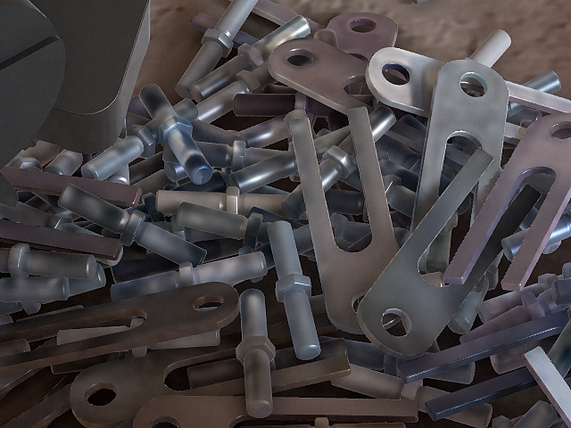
What's the distance to the point at (378, 250) from the camera position?
Options: 73.3 cm | 39.8 cm
=> 73.3 cm
If I'm looking through this camera, how far away is the grey forked plate at (436, 304)?
Options: 72.0 cm | 153.4 cm | 33.8 cm
=> 72.0 cm
How much distance separates the camera from the point at (560, 214)?
Options: 185.2 cm | 116.8 cm | 73.7 cm
=> 73.7 cm
From the viewpoint of this shot, is the point at (365, 273) under 170 cm away?
Options: Yes | No
=> Yes
Distance of the point at (436, 188) from the lens?
Options: 132.2 cm | 75.0 cm
=> 75.0 cm
Looking at this photo, what's the depth of the point at (102, 213)?
Options: 74.1 cm | 304.6 cm | 150.3 cm
=> 74.1 cm
How far does the camera sit from the point at (192, 378)?
Options: 146.1 cm | 296.8 cm | 71.9 cm | 35.4 cm
=> 71.9 cm
